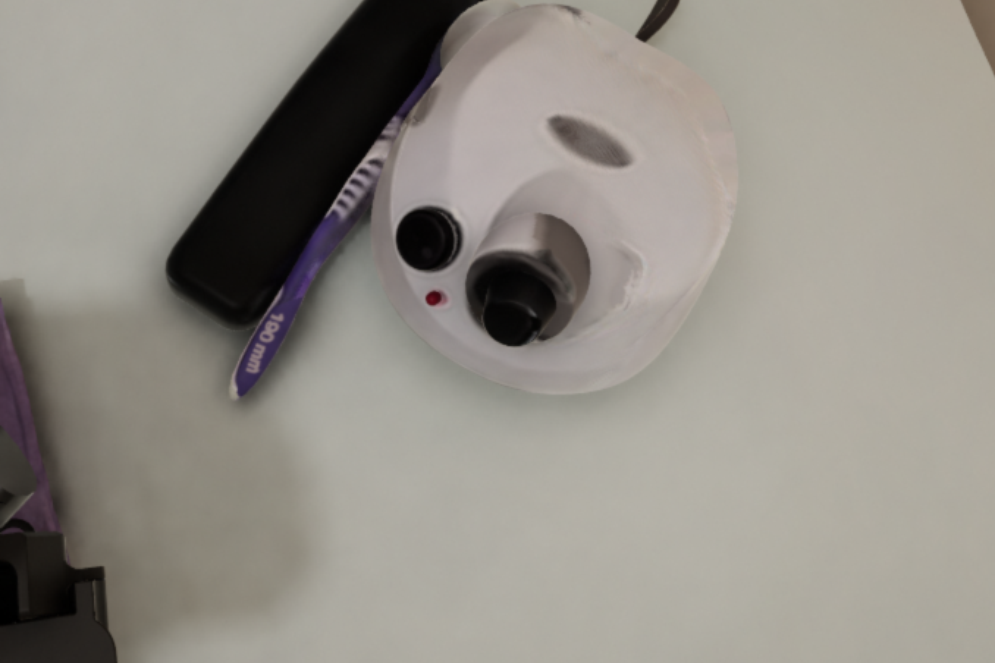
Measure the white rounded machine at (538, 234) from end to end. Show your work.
Actual span: about 14.3 cm
Edges: (472, 372), (635, 36)
Apparent span = sqrt((635 - 472)^2 + (372 - 36)^2) = 373 px
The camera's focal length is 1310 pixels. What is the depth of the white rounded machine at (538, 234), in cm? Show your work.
Depth = focal length * actual span / apparent span = 1310 * 14.3 / 373 = 50.2 cm
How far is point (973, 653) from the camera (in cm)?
53.4
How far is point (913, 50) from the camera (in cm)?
64.0
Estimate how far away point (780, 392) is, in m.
0.56
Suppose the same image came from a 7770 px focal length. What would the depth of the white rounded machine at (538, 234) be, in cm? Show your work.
Depth = focal length * actual span / apparent span = 7770 * 14.3 / 373 = 297.9 cm
